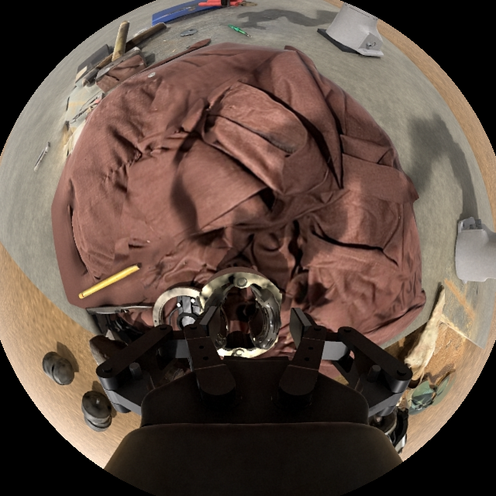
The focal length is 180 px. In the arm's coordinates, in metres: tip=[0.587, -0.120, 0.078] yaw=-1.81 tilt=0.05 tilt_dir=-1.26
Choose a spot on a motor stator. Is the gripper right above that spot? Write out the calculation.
Motor stator: at (242, 346)
Going straight down, the gripper lands at: (252, 293)
Gap right in the image: about -0.011 m
Gap up in the image: about -0.044 m
Image right, in the arm's axes = (cos(yaw), sin(yaw)) = (cos(-1.81), sin(-1.81)) = (-0.237, -0.972)
Image up, in the arm's axes = (-sin(yaw), cos(yaw)) = (0.972, -0.237)
Move = gap right * image right + gap up * image up = -0.011 * (-0.237, -0.972) + (-0.044) * (0.972, -0.237) = (-0.040, 0.021) m
New position = tip + move = (0.587, -0.120) + (-0.040, 0.021) = (0.547, -0.099) m
Distance to move = sqrt((-0.040)^2 + 0.021^2) = 0.045 m
Lined up (within 0.02 m)? 0.045 >= 0.02, so no
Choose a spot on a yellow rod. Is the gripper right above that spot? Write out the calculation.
Yellow rod: at (125, 273)
Going straight down, the gripper lands at: (252, 293)
Gap right in the image: about -0.179 m
Gap up in the image: about 0.018 m
Image right, in the arm's axes = (cos(yaw), sin(yaw)) = (cos(-1.81), sin(-1.81)) = (-0.237, -0.972)
Image up, in the arm's axes = (-sin(yaw), cos(yaw)) = (0.972, -0.237)
Move = gap right * image right + gap up * image up = -0.179 * (-0.237, -0.972) + 0.018 * (0.972, -0.237) = (0.060, 0.170) m
New position = tip + move = (0.587, -0.120) + (0.060, 0.170) = (0.647, 0.050) m
Distance to move = sqrt(0.060^2 + 0.170^2) = 0.180 m
Lined up (within 0.02 m)? 0.180 >= 0.02, so no
